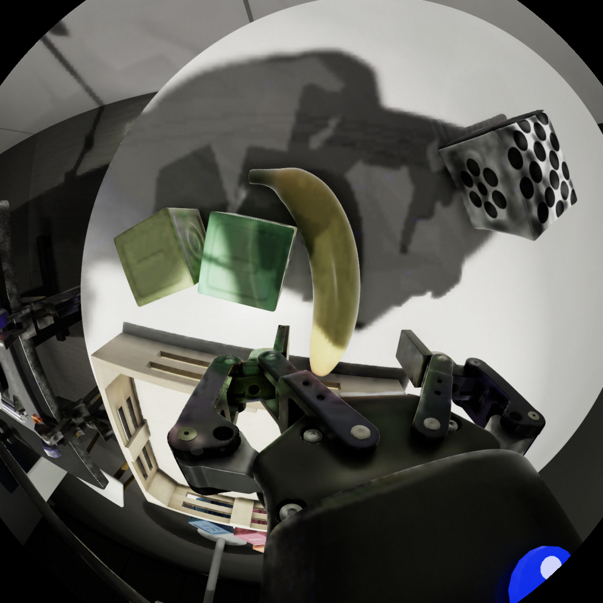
depth to the yellow green block at [169, 251]	15.0 centimeters
depth order point [407, 407] vs the yellow banana toy at [328, 217] - farther	The yellow banana toy at [328, 217]
greater camera distance (point [370, 426], point [284, 344])	Point [284, 344]
real distance point [88, 290] to the yellow banana toy at [328, 217]	26.4 centimeters
camera-to-point [58, 148] distance	73.5 centimeters
depth to point [235, 52]	14.5 centimeters
point [151, 327] z-depth	22.5 centimeters
